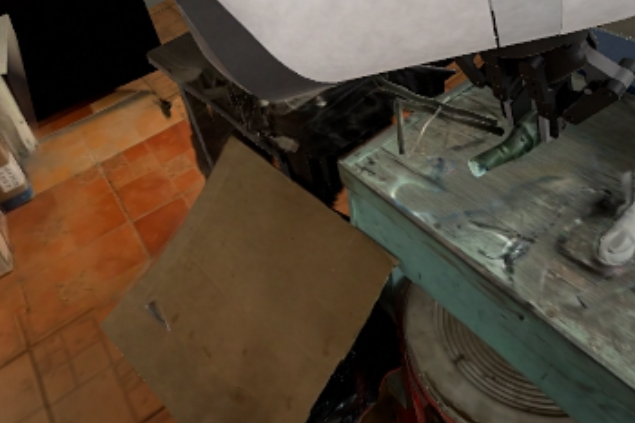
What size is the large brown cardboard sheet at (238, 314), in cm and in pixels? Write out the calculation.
Real size ≈ 42.7 cm
Endpoints: (175, 419), (313, 194)
Size in pixels = √((313 - 175)² + (419 - 194)²) = 264 px
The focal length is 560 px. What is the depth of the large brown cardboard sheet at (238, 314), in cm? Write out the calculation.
Depth = focal length · real size / size in pixels = 560 · 42.7 / 264 = 90.6 cm
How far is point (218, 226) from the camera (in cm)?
105.7
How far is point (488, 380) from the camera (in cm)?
73.2
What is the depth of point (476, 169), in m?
0.409
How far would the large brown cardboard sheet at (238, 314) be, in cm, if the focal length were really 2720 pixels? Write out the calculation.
Depth = focal length · real size / size in pixels = 2720 · 42.7 / 264 = 439.9 cm
